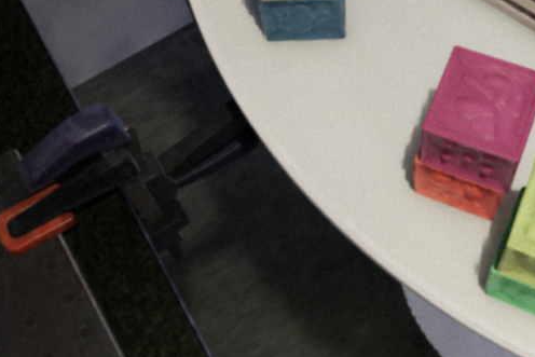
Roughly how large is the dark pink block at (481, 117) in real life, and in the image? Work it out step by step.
Physical span ≈ 5.5 cm
Edge pixels: (431, 100), (529, 134)
Apparent span = sqrt((529 - 431)^2 + (134 - 100)^2) = 104 px
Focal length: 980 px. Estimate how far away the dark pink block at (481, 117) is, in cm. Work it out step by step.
Distance = focal length * physical span / apparent span = 980 * 5.5 / 104 = 51.8 cm
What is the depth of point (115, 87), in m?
1.84
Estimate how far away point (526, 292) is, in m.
0.55
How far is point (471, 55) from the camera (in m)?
0.54
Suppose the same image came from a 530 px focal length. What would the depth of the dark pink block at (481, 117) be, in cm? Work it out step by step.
Distance = focal length * physical span / apparent span = 530 * 5.5 / 104 = 28.0 cm
